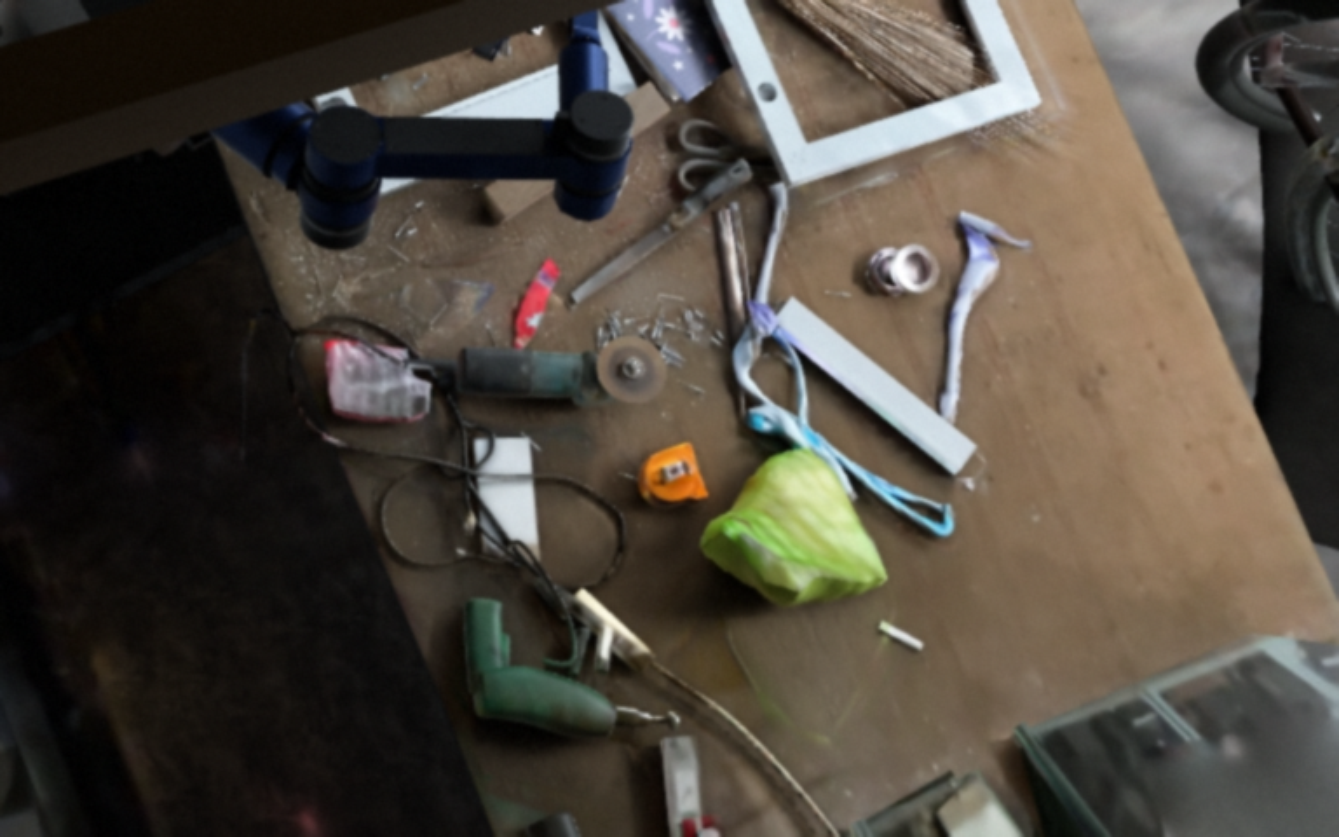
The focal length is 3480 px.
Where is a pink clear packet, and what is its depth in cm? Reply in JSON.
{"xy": [394, 393], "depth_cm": 441.1}
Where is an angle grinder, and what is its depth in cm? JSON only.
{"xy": [590, 370], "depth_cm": 445.2}
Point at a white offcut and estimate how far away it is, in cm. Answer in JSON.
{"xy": [888, 391], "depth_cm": 460.4}
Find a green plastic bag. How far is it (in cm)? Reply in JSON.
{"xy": [806, 530], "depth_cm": 446.7}
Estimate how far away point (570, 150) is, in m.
3.92
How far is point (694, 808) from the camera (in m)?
4.38
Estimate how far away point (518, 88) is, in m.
4.57
